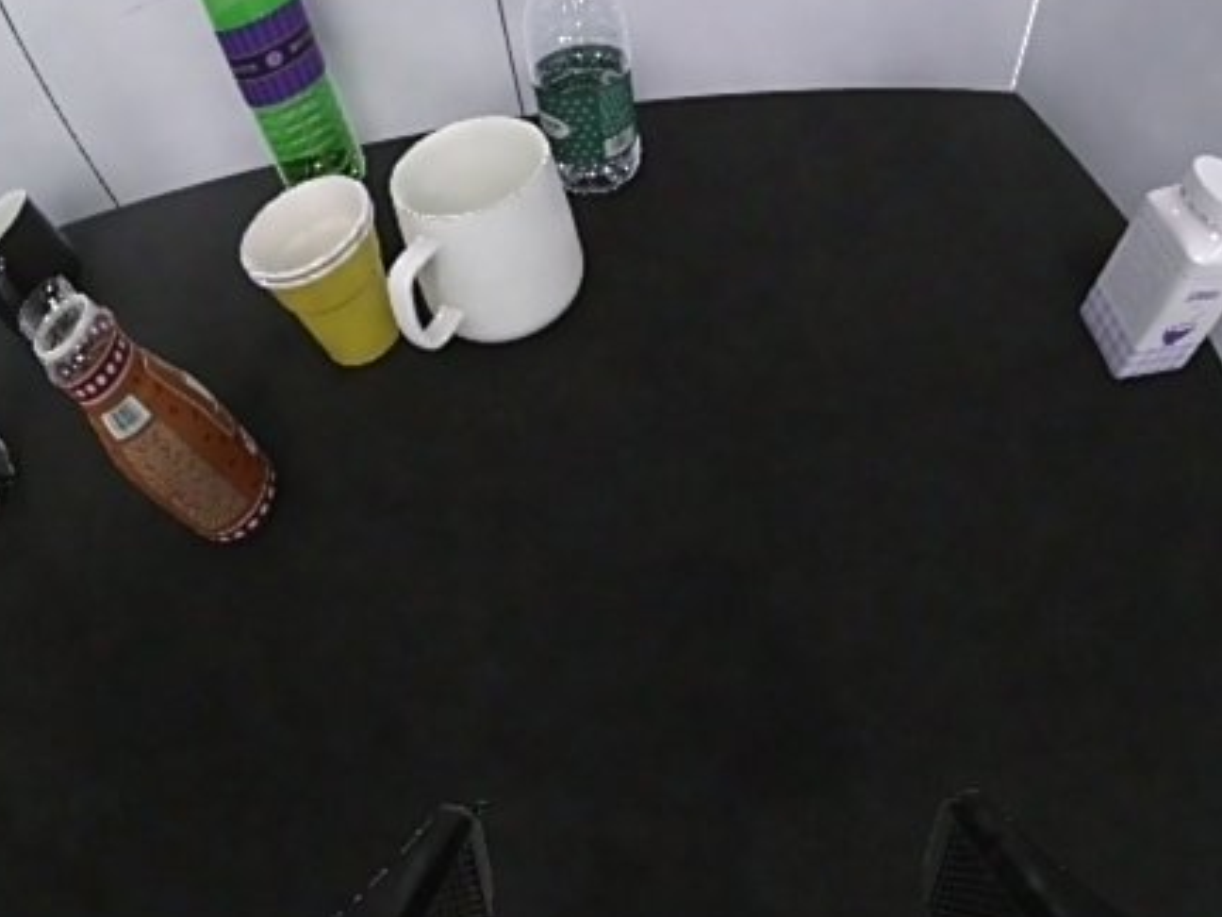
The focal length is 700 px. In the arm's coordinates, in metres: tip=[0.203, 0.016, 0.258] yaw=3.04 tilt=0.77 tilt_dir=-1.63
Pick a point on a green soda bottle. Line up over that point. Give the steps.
Green soda bottle: pixel (284, 60)
Going straight down, the gripper lands at: (711, 822)
Gap right in the image ≈ -0.255 m
Gap up in the image ≈ 0.367 m
Image right, in the arm's axes = (cos(yaw), sin(yaw)) = (cos(3.04), sin(3.04)) = (-0.995, 0.101)
Image up, in the arm's axes = (-sin(yaw), cos(yaw)) = (-0.101, -0.995)
Move = gap right × image right + gap up × image up = -0.255 × (-0.995, 0.101) + 0.367 × (-0.101, -0.995) = (0.217, -0.391) m
New position = tip + move = (0.203, 0.016) + (0.217, -0.391) = (0.420, -0.375) m
Length of the move = √(0.217² + (-0.391)²) = 0.447 m
Lined up before the move (within 0.02 m)? 0.447 ≥ 0.02, so no
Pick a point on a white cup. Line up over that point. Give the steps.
White cup: pixel (485, 244)
Going straight down, the gripper lands at: (711, 822)
Gap right in the image ≈ -0.102 m
Gap up in the image ≈ 0.238 m
Image right, in the arm's axes = (cos(yaw), sin(yaw)) = (cos(3.04), sin(3.04)) = (-0.995, 0.101)
Image up, in the arm's axes = (-sin(yaw), cos(yaw)) = (-0.101, -0.995)
Move = gap right × image right + gap up × image up = -0.102 × (-0.995, 0.101) + 0.238 × (-0.101, -0.995) = (0.077, -0.247) m
New position = tip + move = (0.203, 0.016) + (0.077, -0.247) = (0.280, -0.231) m
Length of the move = √(0.077² + (-0.247)²) = 0.259 m
Lined up before the move (within 0.02 m)? 0.259 ≥ 0.02, so no
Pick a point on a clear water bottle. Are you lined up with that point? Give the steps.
Clear water bottle: pixel (561, 29)
Going straight down, the gripper lands at: (711, 822)
Gap right in the image ≈ -0.073 m
Gap up in the image ≈ 0.353 m
Image right, in the arm's axes = (cos(yaw), sin(yaw)) = (cos(3.04), sin(3.04)) = (-0.995, 0.101)
Image up, in the arm's axes = (-sin(yaw), cos(yaw)) = (-0.101, -0.995)
Move = gap right × image right + gap up × image up = -0.073 × (-0.995, 0.101) + 0.353 × (-0.101, -0.995) = (0.037, -0.359) m
New position = tip + move = (0.203, 0.016) + (0.037, -0.359) = (0.240, -0.343) m
Length of the move = √(0.037² + (-0.359)²) = 0.361 m
Lined up (within 0.02 m)? 0.361 ≥ 0.02, so no
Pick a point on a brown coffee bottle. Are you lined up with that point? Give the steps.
Brown coffee bottle: pixel (137, 423)
Going straight down, the gripper lands at: (711, 822)
Gap right in the image ≈ -0.232 m
Gap up in the image ≈ 0.120 m
Image right, in the arm's axes = (cos(yaw), sin(yaw)) = (cos(3.04), sin(3.04)) = (-0.995, 0.101)
Image up, in the arm's axes = (-sin(yaw), cos(yaw)) = (-0.101, -0.995)
Move = gap right × image right + gap up × image up = -0.232 × (-0.995, 0.101) + 0.120 × (-0.101, -0.995) = (0.219, -0.143) m
New position = tip + move = (0.203, 0.016) + (0.219, -0.143) = (0.422, -0.127) m
Length of the move = √(0.219² + (-0.143)²) = 0.262 m
Lined up (within 0.02 m)? 0.262 ≥ 0.02, so no
